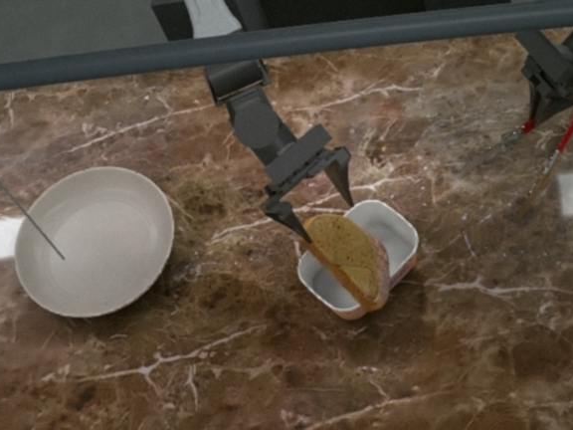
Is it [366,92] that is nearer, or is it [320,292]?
[320,292]

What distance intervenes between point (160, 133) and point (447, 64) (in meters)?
0.46

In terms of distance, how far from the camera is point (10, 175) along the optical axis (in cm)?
222.5

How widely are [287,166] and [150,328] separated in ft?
1.35

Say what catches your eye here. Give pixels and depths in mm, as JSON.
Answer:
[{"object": "bread slice", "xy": [329, 244], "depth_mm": 1952}, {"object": "light grey plate", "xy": [108, 238], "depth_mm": 2123}]

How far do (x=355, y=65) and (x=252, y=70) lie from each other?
39.6 centimetres

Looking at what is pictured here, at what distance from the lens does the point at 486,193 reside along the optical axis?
2.03 meters

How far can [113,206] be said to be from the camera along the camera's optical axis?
2148 mm

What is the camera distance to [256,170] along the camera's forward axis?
213.1 cm

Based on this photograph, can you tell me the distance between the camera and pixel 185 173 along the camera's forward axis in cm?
215.6

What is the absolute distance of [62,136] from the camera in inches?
88.11

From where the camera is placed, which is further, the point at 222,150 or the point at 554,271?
the point at 222,150

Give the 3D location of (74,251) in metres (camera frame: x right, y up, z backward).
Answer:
(-0.323, -0.055, -2.126)

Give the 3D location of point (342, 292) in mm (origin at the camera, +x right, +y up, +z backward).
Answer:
(80, -110, -2002)

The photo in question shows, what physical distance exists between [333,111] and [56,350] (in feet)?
1.81

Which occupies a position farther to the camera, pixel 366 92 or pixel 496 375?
pixel 366 92

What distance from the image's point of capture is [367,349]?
1.96 meters

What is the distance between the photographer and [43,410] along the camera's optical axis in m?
2.02
